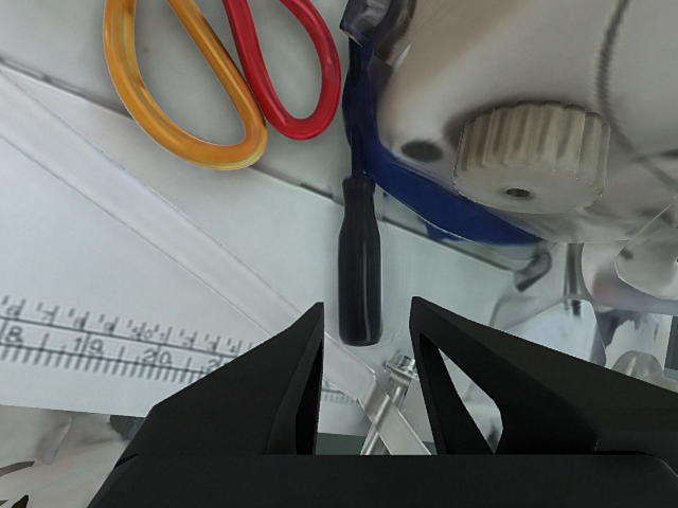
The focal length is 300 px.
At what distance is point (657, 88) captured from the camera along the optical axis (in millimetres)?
74

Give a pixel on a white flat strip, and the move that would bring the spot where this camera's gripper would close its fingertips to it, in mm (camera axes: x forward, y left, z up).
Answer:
(129,200), offset (6, 97, 45)

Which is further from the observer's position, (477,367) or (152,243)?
(152,243)

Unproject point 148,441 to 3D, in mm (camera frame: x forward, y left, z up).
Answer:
(38, 24, -24)

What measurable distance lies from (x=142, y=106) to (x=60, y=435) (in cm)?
24.2

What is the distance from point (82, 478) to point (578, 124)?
1.332 feet

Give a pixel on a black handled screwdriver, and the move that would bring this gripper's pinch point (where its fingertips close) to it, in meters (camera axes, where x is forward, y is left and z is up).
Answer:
(357, 277), offset (0.028, 0.002, 0.012)

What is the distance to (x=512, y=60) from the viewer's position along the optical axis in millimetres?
81

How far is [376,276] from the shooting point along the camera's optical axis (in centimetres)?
14.7

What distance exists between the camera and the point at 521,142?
83mm

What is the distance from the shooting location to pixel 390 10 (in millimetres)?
108

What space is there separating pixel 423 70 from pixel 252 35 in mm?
80

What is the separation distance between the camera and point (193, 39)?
0.13 m

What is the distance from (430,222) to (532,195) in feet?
0.28

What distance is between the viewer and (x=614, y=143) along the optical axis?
9.7 centimetres

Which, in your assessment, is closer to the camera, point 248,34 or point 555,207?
point 555,207

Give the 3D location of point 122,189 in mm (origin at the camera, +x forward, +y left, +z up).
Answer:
(122, 88, 26)

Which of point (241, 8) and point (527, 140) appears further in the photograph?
point (241, 8)

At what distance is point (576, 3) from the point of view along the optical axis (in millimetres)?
64

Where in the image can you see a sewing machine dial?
(511, 157)
